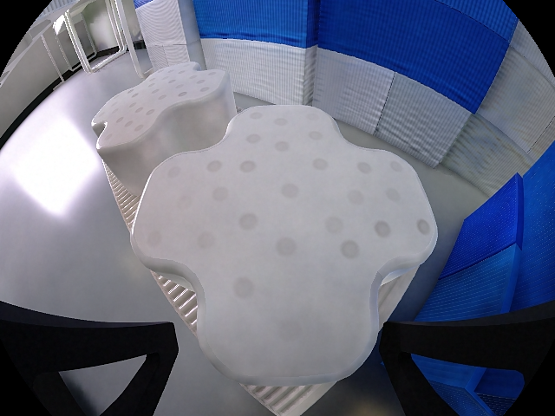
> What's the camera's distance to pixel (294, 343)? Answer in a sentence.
Pixel (294, 343) sits 5.2 cm from the camera.
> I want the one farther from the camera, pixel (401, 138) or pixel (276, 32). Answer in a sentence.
Of pixel (401, 138) and pixel (276, 32), the more distant from the viewpoint is pixel (401, 138).
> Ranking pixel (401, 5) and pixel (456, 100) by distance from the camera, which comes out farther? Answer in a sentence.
Of pixel (401, 5) and pixel (456, 100), the one with the larger depth is pixel (456, 100).
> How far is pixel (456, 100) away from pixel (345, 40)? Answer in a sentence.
Pixel (345, 40) lies at a distance from pixel (456, 100) of about 21.5 cm.
